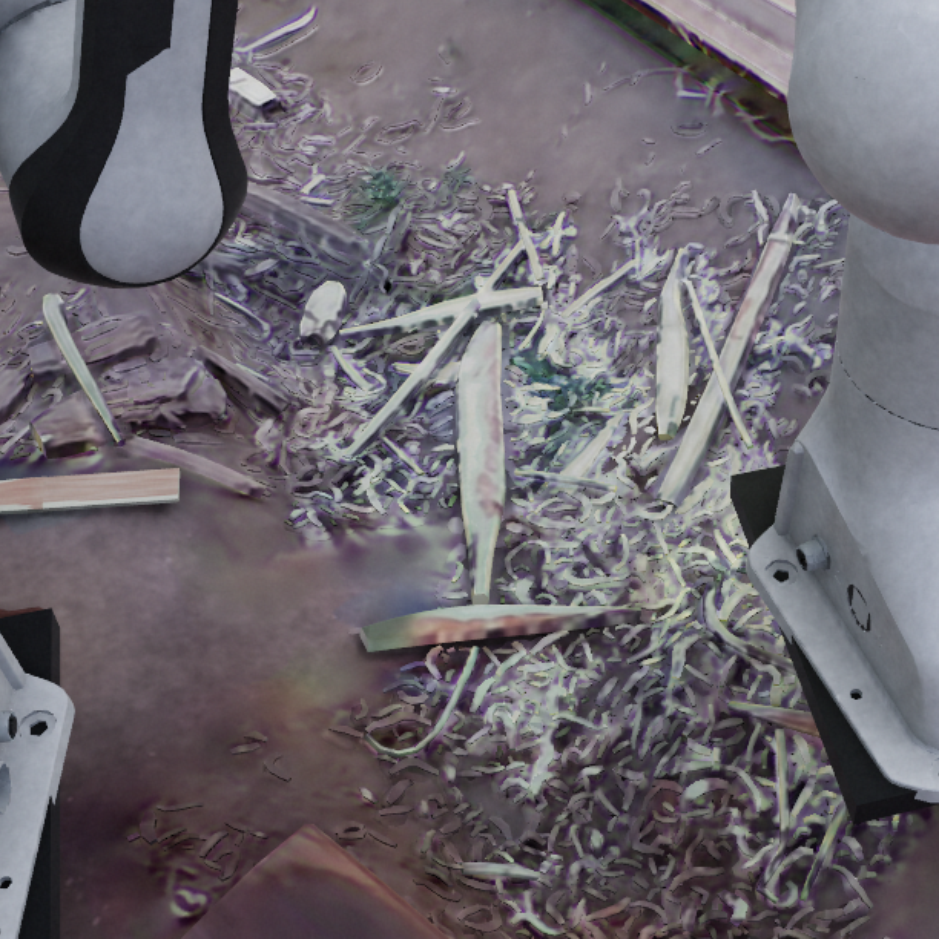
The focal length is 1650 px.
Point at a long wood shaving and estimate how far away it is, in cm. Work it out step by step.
Position in the image: (784, 772)
Opposite edges: (776, 902), (785, 735)
Size in pixels = sqrt((785 - 776)**2 + (902 - 735)**2) = 167 px
True size ~ 9.5 cm
Depth = focal length * true size / size in pixels = 1650 * 9.5 / 167 = 93.9 cm
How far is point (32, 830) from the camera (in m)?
0.729
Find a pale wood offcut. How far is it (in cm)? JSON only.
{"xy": [482, 359], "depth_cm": 116.5}
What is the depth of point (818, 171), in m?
0.576
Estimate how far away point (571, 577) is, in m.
1.016
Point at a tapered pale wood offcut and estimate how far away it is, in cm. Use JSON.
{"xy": [675, 347], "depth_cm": 113.2}
